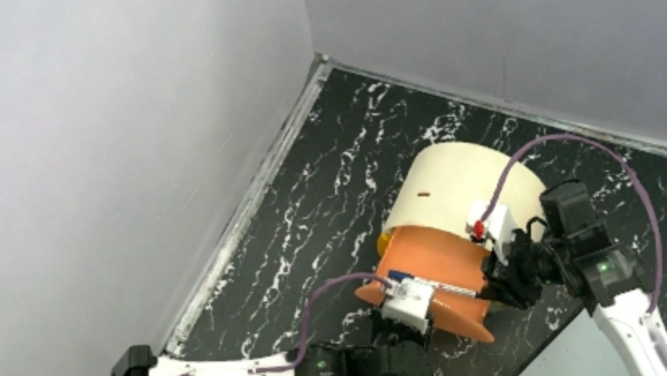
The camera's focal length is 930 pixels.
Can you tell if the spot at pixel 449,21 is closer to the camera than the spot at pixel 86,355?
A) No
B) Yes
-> A) No
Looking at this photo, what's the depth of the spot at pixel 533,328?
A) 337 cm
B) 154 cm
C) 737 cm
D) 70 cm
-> B) 154 cm
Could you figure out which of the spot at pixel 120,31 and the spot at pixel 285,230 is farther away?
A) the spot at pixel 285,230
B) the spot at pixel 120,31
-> A) the spot at pixel 285,230
